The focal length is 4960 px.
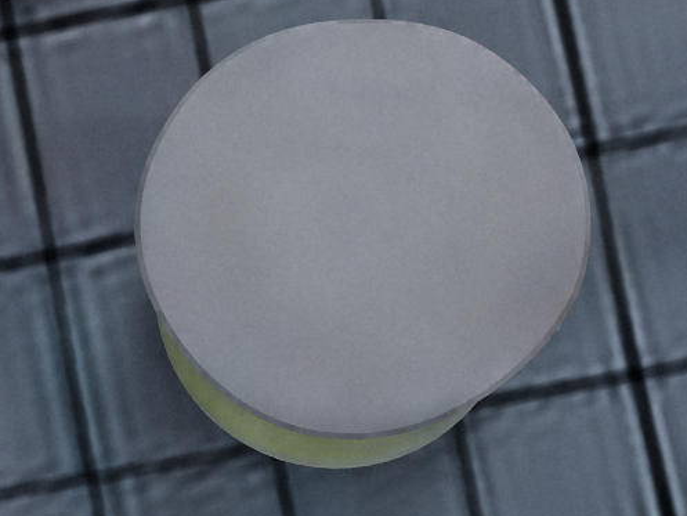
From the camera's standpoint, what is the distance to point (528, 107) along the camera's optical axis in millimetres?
895

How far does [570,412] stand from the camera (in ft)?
3.358

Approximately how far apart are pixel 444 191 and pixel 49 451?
0.162 meters

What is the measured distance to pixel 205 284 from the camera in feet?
2.921

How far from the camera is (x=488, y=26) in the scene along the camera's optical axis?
1.037 metres

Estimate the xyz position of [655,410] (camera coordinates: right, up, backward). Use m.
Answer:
(0.064, -0.031, -1.024)

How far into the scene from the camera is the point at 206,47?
3.403ft

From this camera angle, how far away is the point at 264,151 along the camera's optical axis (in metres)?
0.894

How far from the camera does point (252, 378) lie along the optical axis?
0.887m

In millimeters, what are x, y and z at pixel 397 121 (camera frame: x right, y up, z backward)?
(10, 25, -895)

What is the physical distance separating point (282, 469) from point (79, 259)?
61 millimetres

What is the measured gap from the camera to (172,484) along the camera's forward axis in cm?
102.2

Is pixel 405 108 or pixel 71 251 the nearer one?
pixel 405 108

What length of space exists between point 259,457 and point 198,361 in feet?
0.450

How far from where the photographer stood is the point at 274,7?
3.407ft

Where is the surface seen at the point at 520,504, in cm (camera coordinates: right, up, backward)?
(3.6, -5.1, -102.1)

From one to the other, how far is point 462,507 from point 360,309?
140 mm

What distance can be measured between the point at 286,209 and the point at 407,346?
3.3 centimetres

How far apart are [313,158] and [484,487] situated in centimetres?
14.7
